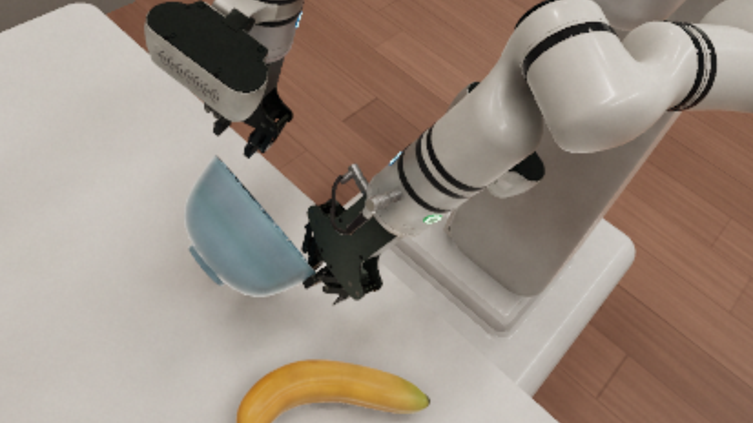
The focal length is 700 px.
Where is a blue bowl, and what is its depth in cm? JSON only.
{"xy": [261, 250], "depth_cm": 59.5}
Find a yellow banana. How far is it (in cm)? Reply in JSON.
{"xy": [402, 400], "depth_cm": 66.7}
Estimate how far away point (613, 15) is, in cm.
65.6
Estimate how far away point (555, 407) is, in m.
1.494
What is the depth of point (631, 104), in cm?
37.9
